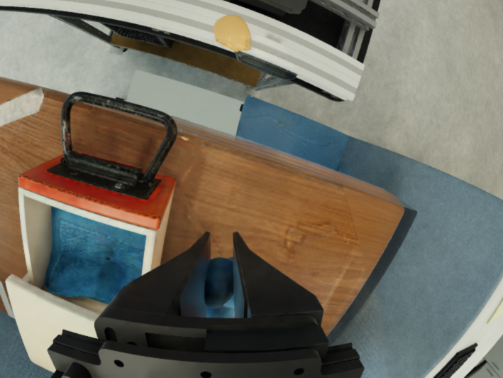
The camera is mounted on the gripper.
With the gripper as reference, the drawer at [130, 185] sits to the left.
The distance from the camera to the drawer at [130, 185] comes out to 7 inches.
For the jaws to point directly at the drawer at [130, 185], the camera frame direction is up.
